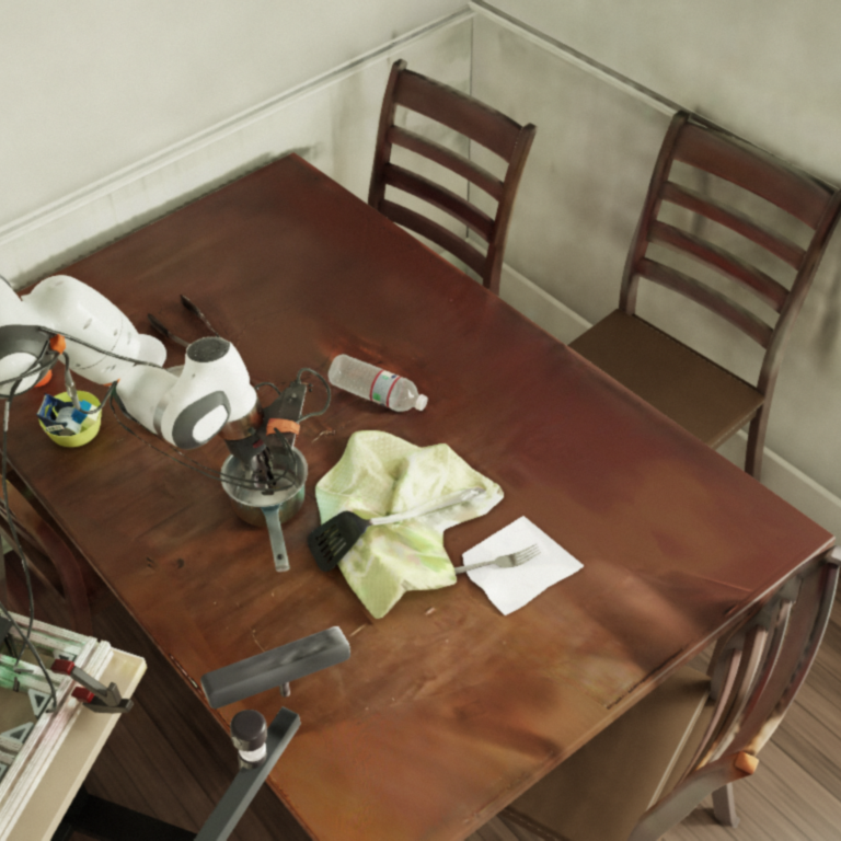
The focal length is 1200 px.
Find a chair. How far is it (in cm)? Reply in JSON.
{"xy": [693, 393], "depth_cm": 265.9}
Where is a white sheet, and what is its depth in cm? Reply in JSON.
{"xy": [540, 574], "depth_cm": 202.3}
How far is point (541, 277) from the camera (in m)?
3.348
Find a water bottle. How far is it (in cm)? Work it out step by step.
Position in the image: (387, 384)
Opposite edges: (330, 366), (416, 400)
Size in the image = √((416 - 330)² + (400 - 366)²) = 92 px
True size ≈ 17.9 cm
Depth = focal length × true size / size in the image = 1200 × 17.9 / 92 = 233.5 cm
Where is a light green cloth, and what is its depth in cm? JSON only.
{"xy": [435, 472], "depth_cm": 216.2}
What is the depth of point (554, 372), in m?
2.333
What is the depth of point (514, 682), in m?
1.895
